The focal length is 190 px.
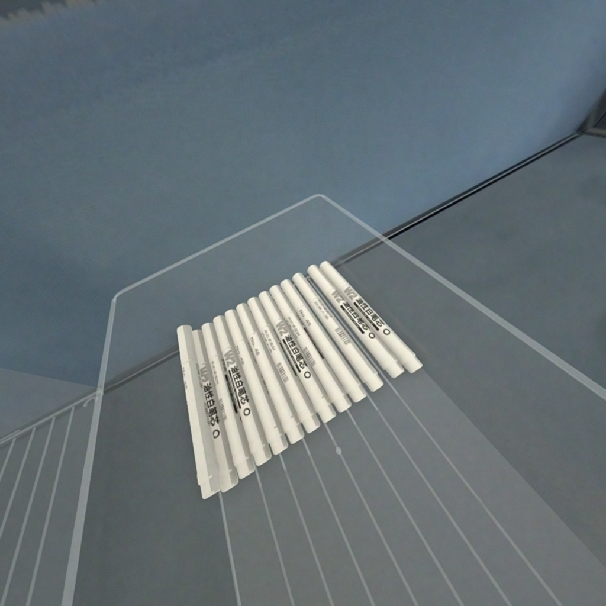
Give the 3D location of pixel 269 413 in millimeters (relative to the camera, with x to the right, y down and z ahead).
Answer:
(-26, 86, 150)

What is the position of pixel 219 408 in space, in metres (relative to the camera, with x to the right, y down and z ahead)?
(-0.070, 0.088, 0.163)

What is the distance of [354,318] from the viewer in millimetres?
178

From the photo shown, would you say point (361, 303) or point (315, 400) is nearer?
point (315, 400)

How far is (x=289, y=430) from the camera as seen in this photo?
142 mm

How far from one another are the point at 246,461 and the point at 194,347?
106 mm

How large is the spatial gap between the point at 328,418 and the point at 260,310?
11.7cm

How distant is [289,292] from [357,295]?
2.80 inches

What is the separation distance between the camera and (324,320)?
0.18 metres

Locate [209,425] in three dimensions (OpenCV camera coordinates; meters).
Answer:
(-0.071, 0.093, 0.147)

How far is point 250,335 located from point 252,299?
43 mm

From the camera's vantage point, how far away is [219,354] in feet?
0.62

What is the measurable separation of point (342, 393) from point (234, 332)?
11.6cm

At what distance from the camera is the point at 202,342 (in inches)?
7.82

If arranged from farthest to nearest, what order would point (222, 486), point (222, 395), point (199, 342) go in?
point (199, 342) → point (222, 395) → point (222, 486)

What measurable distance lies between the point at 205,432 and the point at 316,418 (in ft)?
0.27

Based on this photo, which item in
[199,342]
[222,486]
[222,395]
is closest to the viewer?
[222,486]

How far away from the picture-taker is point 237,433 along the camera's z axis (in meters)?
0.15

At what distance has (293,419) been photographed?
0.477 ft

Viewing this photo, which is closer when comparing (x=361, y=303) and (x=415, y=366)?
(x=415, y=366)

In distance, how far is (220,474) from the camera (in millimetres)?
135

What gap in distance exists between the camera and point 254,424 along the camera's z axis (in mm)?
148

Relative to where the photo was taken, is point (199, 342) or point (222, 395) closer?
point (222, 395)
